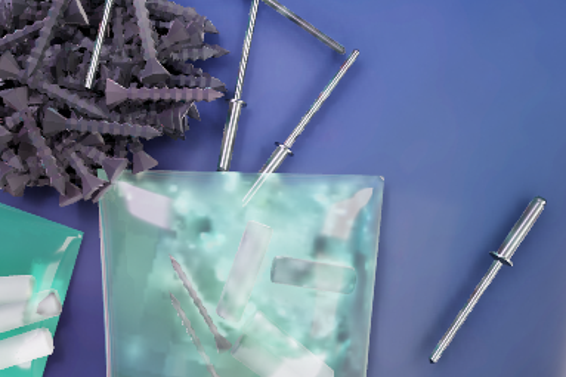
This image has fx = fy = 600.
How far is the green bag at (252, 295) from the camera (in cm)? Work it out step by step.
Physical span ≈ 6.3 cm
Endpoints: (103, 291), (372, 299)
Span in pixels = √((372 − 103)² + (299 − 291)²) = 269 px
Distance = focal length × physical span ÷ span in pixels = 600 × 6.3 ÷ 269 = 14.1 cm
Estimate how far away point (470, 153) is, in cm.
15.1
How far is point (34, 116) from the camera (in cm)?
14.0
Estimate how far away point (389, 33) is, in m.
0.152
